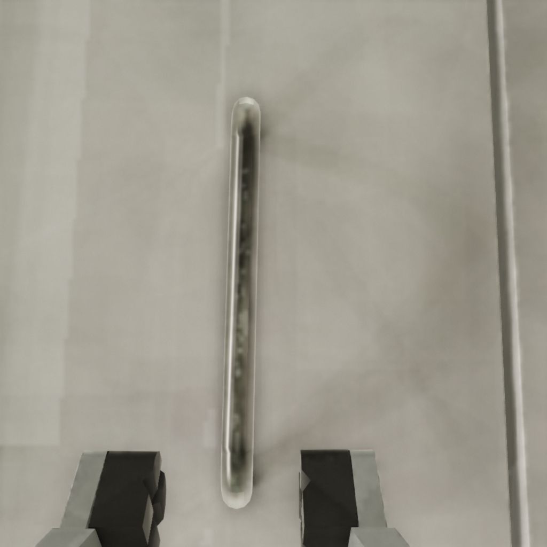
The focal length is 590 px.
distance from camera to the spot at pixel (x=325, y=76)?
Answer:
18.7 cm
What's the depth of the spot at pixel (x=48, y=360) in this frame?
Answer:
17.0 cm
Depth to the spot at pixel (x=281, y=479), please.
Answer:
16.7 cm
